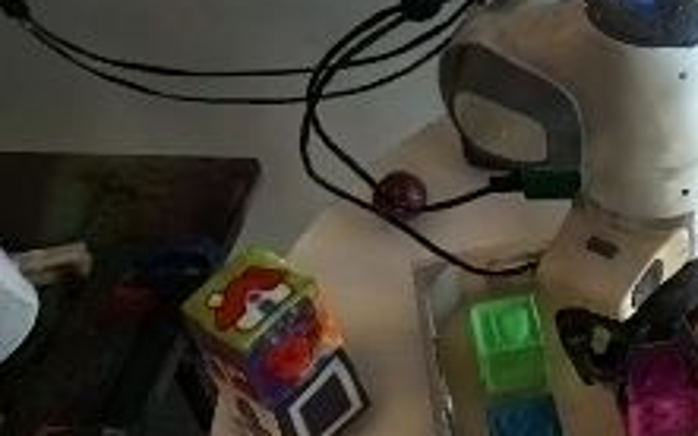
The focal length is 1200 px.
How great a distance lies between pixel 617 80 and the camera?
0.657 m

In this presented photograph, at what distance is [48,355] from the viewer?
3.896ft

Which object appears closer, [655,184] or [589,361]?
[655,184]

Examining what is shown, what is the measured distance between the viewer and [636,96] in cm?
65.8

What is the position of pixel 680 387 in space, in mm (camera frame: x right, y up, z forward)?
(242, -124, 865)

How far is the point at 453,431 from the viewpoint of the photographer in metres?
0.962

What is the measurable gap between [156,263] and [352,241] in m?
0.199

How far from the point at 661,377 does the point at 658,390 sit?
1.1 centimetres

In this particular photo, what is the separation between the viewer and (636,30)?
2.115 feet

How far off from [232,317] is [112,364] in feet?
0.941

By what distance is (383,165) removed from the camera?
1235 mm

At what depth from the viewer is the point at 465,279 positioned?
106.3 centimetres

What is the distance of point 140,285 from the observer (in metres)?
1.208

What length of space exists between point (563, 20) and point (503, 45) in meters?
0.045

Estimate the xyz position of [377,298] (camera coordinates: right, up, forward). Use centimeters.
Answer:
(2.7, -7.3, 110.9)

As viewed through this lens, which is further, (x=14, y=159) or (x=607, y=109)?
(x=14, y=159)

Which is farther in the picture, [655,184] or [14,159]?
[14,159]

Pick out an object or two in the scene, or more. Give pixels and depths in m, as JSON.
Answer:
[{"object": "patterned cube", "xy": [326, 396], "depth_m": 0.977}, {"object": "green block", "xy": [500, 364], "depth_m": 0.972}]
